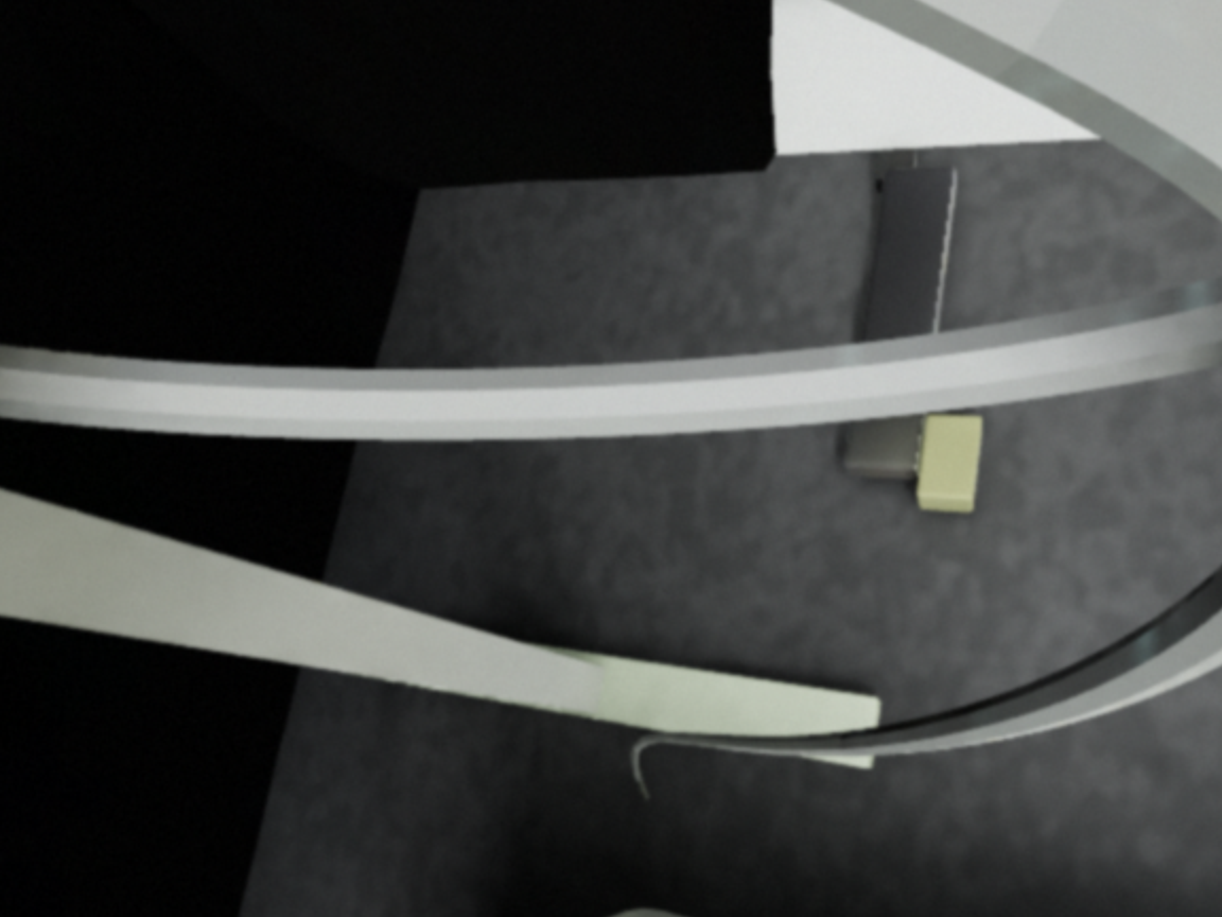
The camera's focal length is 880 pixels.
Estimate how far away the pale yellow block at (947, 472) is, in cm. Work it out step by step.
True size ~ 9.3 cm
Opposite edges: (943, 511), (954, 416)
Apparent size = sqrt((954 - 943)**2 + (511 - 416)**2) = 96 px
Distance from the camera = focal length * true size / apparent size = 880 * 9.3 / 96 = 85.3 cm
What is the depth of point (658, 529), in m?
1.00
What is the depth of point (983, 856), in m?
0.82
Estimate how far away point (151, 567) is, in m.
0.42
